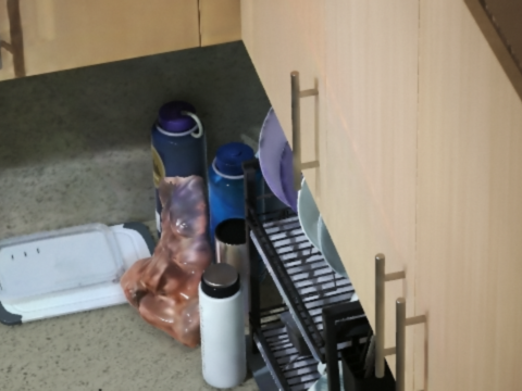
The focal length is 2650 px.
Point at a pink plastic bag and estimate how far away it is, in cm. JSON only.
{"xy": [183, 212], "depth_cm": 453.3}
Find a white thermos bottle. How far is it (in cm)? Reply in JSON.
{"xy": [221, 330], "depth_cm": 432.2}
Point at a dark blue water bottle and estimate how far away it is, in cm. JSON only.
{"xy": [171, 140], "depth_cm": 453.1}
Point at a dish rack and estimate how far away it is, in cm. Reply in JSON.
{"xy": [332, 315], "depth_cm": 393.5}
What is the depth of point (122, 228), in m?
4.726
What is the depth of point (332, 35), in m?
3.544
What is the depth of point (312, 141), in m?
3.791
